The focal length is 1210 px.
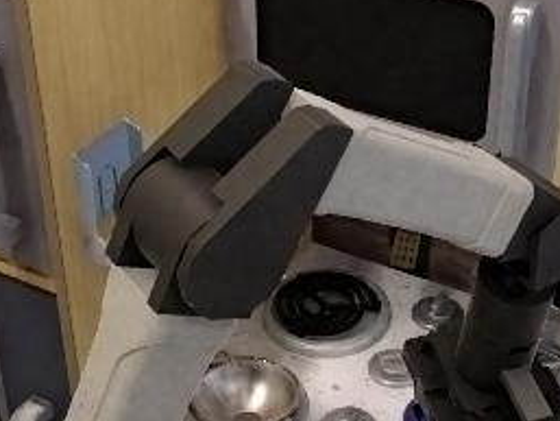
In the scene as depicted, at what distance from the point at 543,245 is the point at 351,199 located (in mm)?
165

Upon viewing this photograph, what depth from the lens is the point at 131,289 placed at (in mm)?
667

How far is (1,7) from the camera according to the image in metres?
0.888

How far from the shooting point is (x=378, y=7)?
0.981m

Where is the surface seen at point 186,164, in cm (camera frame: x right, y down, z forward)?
(-5.2, -2.6, 67.2)

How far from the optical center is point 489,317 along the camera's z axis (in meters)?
0.843

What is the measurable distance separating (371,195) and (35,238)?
1.307 ft

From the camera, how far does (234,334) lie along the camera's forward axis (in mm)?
1227

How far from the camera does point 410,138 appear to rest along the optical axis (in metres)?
0.713

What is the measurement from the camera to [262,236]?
2.091 feet

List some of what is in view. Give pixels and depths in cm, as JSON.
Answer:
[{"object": "silver metal bowl", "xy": [253, 393], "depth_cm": 111.3}]

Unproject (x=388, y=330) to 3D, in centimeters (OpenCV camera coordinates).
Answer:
(11.1, 12.1, 122.6)

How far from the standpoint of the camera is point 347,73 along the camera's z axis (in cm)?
103.0
